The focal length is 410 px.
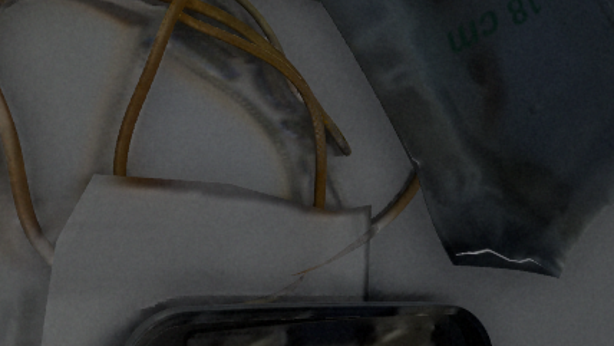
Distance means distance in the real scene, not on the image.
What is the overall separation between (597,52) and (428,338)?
8.9 cm

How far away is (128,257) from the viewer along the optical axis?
6.7 cm

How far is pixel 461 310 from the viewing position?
8.5cm

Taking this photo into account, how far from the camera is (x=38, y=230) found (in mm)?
62

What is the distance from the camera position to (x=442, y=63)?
0.095 metres

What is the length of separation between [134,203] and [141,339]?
0.076ft

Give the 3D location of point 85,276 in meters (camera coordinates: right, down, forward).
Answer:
(-0.037, 0.017, 0.064)

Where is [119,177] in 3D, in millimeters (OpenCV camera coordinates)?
(-33, 1, 69)

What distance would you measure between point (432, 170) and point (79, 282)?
70 mm

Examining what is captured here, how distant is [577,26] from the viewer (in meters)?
0.115

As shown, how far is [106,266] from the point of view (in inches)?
2.58

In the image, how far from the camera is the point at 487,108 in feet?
0.322

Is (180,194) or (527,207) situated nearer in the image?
(180,194)

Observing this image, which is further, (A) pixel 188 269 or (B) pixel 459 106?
(B) pixel 459 106

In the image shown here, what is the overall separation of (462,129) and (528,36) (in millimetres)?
34

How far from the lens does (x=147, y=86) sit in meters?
0.074
